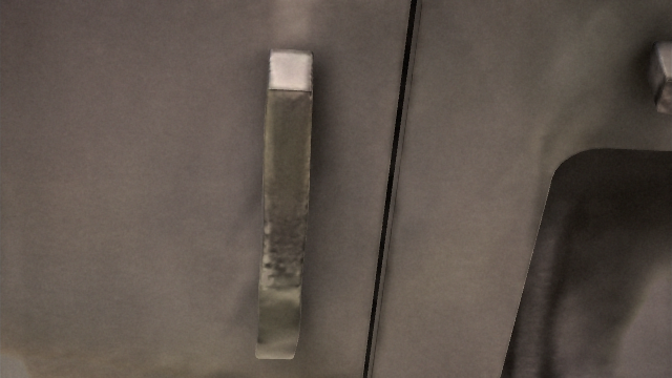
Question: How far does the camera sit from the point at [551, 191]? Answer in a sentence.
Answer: Looking through the camera, the point at [551, 191] is about 15.8 inches away.

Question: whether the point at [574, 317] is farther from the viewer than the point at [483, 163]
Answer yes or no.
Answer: Yes.

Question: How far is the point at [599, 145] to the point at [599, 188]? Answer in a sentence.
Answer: The 3D distance between the point at [599, 145] and the point at [599, 188] comes to 1.1 inches.

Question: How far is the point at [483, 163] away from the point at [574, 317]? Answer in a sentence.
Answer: The point at [483, 163] and the point at [574, 317] are 3.8 inches apart.

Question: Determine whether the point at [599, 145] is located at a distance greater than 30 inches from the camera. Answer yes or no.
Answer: No.

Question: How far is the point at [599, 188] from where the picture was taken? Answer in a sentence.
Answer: The point at [599, 188] appears at a camera distance of 15.8 inches.

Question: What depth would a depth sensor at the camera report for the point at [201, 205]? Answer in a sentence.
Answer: Measured from the camera, the point at [201, 205] is 15.5 inches away.

